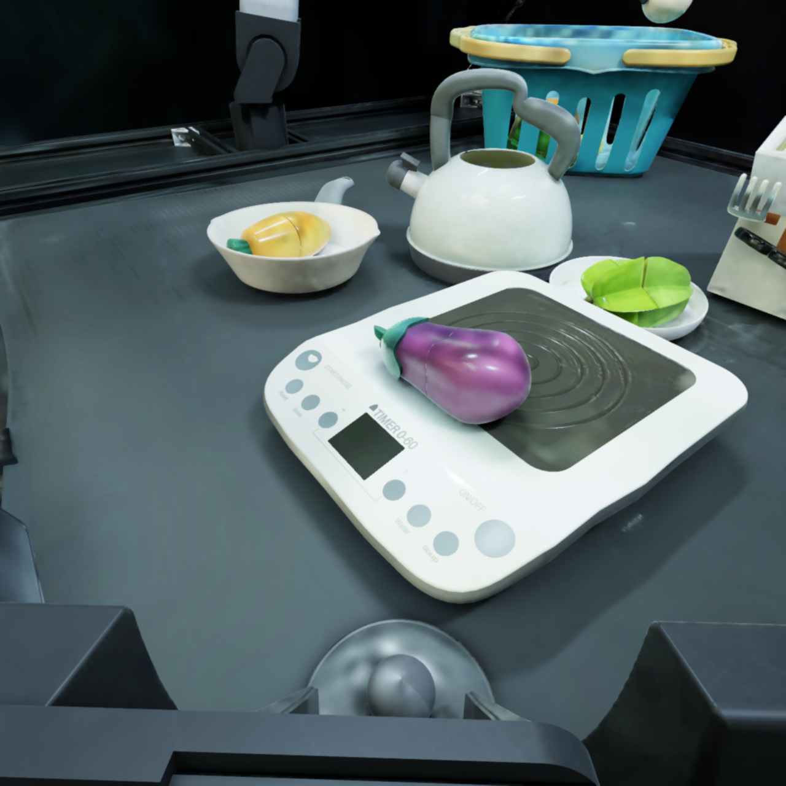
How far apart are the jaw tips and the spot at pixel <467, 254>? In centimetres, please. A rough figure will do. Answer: Something like 29cm.
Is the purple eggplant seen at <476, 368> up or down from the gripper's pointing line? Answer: It's up.
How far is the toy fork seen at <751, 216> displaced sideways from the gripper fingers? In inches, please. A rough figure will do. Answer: Estimate: 8in right.
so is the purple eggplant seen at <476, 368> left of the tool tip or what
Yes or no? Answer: no
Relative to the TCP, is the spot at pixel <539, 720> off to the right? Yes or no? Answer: yes
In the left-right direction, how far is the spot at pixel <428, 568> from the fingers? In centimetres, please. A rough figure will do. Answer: About 1cm right.
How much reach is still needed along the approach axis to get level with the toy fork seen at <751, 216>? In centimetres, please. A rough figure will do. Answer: Something like 22cm.
